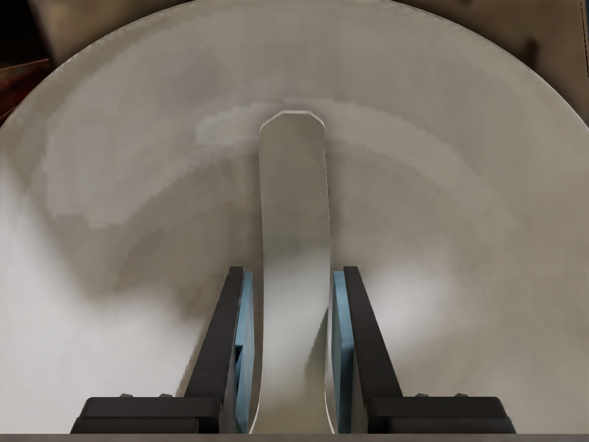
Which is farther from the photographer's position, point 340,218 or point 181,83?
point 340,218

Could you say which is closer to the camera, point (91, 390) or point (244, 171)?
point (244, 171)

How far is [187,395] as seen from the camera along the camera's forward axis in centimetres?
14.2

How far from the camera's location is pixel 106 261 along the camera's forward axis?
224 mm

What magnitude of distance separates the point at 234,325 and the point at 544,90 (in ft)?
0.35

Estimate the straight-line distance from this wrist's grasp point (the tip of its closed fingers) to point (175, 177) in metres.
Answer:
0.06

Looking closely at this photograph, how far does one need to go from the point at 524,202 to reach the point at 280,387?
9.2 cm

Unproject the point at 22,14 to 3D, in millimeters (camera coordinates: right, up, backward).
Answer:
(-220, 168, -554)

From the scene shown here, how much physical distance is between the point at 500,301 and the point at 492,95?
72 millimetres

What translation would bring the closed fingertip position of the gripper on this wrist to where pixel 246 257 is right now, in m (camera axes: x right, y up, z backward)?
(-0.016, 0.015, -0.021)

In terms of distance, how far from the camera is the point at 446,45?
0.19m

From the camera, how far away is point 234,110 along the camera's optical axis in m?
0.20

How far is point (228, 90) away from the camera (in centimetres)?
19.6

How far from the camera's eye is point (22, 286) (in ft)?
0.73

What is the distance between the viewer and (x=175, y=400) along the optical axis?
13.5 centimetres

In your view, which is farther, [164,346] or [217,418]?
[164,346]

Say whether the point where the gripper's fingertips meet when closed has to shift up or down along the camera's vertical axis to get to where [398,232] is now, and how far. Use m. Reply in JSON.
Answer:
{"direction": "up", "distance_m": 0.024}

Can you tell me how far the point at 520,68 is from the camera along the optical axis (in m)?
0.19

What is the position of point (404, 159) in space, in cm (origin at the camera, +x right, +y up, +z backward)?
(3.3, 1.9, -20.8)

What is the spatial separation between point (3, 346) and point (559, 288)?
0.18 metres

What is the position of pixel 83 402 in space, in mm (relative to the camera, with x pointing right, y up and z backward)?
(-75, -64, -242)

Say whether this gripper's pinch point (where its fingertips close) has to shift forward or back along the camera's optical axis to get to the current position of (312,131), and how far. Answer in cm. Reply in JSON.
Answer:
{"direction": "back", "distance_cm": 3.2}

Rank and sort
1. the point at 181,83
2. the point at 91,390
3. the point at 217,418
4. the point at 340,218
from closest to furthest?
the point at 217,418 < the point at 181,83 < the point at 340,218 < the point at 91,390

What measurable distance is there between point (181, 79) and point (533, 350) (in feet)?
0.47

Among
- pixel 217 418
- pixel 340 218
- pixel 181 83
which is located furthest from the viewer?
pixel 340 218

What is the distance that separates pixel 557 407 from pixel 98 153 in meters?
0.17

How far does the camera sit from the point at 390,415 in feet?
0.43
